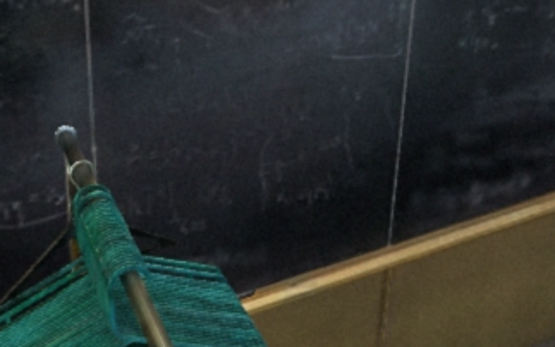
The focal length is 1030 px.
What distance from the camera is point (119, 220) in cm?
141.8

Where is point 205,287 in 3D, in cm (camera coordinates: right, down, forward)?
(-11.2, 17.7, 158.1)

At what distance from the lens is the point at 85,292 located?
4.813 feet

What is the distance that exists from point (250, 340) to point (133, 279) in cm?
25.8

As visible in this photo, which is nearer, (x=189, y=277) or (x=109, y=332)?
(x=109, y=332)

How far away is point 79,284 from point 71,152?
25.6 centimetres

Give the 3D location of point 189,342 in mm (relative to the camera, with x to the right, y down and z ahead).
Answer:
(-119, 231, 1388)

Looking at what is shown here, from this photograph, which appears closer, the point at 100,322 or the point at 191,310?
the point at 100,322

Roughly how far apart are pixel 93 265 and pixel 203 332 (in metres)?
0.184

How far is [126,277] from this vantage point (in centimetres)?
128.7

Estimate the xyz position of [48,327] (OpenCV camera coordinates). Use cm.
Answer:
(-32.3, 21.7, 143.0)

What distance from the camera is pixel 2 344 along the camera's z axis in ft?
4.714

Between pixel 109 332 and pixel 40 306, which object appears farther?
pixel 40 306

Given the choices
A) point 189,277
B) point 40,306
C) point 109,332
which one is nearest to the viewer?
point 109,332

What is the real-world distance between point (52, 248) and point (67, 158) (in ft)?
0.485

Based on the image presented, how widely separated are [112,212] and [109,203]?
0.029 meters

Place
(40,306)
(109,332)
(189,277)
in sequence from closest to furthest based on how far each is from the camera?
(109,332) < (40,306) < (189,277)

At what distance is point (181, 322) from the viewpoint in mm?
1435

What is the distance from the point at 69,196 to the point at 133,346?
0.305 metres

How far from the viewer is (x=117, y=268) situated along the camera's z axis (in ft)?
4.252

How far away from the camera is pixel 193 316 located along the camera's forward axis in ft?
4.811

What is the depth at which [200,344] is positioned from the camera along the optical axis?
1.397m

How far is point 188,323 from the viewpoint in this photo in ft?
4.725
